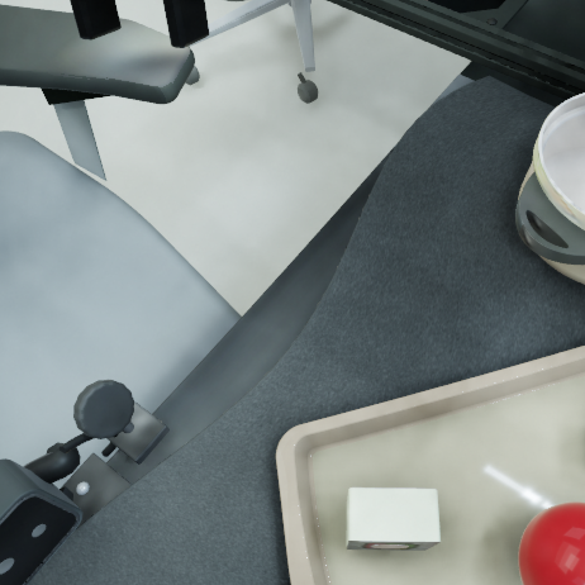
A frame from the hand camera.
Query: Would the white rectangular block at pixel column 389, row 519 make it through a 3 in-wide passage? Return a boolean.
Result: True
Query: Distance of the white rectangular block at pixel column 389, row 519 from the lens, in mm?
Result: Approximately 226 mm.
